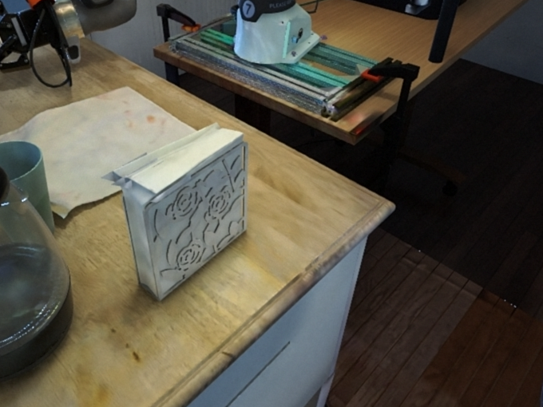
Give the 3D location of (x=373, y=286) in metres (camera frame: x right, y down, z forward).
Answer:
(0.367, 0.299, 1.731)

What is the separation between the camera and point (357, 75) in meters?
1.033

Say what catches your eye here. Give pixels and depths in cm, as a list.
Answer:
- napkin holder (170,275): 55.9 cm

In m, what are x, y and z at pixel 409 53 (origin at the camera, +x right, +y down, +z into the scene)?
(0.357, -0.392, 1.207)

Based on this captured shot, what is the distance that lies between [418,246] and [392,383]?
0.601m

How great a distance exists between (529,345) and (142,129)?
1431 mm

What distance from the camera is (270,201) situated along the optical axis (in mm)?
706

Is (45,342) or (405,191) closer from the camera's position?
(45,342)

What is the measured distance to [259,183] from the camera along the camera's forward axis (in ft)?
2.418

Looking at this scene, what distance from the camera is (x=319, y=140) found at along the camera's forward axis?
2.408 meters

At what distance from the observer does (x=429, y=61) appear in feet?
3.844

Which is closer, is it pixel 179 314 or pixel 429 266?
pixel 179 314

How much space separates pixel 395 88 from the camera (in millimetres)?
1065

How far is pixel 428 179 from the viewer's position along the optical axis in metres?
2.198

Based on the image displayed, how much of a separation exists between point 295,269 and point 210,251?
4.47 inches

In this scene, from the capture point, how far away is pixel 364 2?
1468 mm

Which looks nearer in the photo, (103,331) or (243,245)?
(103,331)

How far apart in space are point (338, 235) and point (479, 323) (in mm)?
1202
